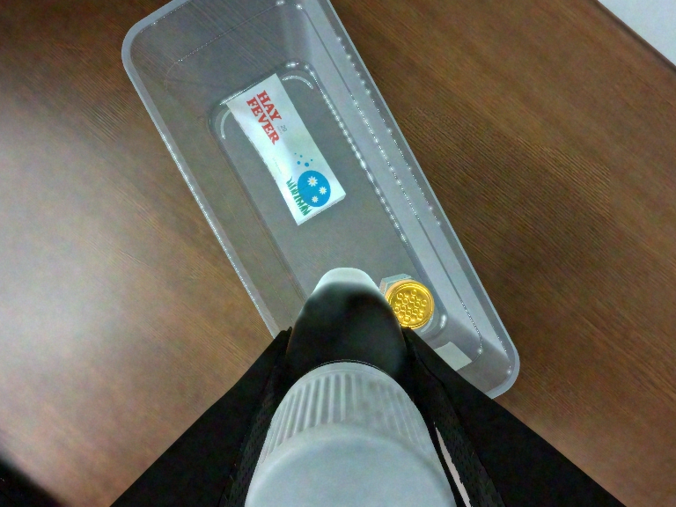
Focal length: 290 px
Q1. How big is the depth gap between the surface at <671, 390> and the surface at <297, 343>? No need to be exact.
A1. 0.22 meters

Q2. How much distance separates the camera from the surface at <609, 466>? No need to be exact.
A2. 0.29 meters

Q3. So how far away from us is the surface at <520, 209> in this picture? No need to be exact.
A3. 0.28 meters

